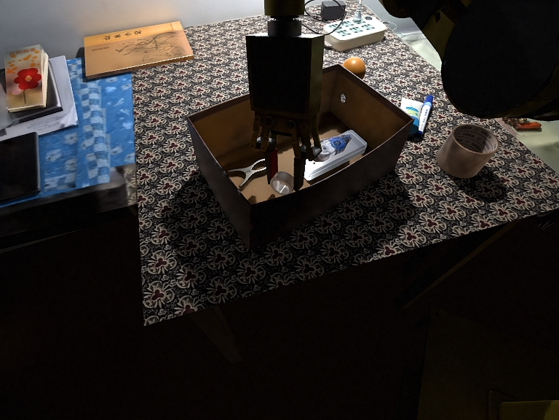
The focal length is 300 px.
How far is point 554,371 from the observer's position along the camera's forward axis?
2.589ft

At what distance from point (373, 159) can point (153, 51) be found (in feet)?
2.060

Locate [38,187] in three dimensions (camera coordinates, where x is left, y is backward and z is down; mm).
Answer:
(416, -519, -38)

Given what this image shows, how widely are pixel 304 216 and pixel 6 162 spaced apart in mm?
550

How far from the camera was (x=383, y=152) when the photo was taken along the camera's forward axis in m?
0.470

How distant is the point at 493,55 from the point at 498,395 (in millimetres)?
900

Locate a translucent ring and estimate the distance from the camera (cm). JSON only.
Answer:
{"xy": [286, 180], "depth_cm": 46.7}

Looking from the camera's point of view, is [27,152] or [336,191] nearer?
[336,191]

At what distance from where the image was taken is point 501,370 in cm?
78.8

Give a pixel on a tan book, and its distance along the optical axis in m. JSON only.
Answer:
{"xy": [162, 51], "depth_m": 0.750}

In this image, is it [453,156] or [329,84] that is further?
[329,84]

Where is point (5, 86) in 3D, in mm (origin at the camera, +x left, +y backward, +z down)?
(596, -653, -268)

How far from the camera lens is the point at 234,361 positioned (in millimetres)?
1005

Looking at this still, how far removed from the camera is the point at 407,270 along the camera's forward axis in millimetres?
1189

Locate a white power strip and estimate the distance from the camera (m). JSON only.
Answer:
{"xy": [348, 28], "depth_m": 0.796}

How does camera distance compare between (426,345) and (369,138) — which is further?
(426,345)

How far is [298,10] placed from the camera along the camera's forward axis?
0.343m

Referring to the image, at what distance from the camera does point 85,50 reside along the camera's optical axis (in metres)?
0.741

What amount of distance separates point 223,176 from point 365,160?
0.675 feet

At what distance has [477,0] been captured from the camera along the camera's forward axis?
174mm

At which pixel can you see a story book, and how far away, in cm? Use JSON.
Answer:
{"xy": [22, 75], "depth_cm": 65.5}
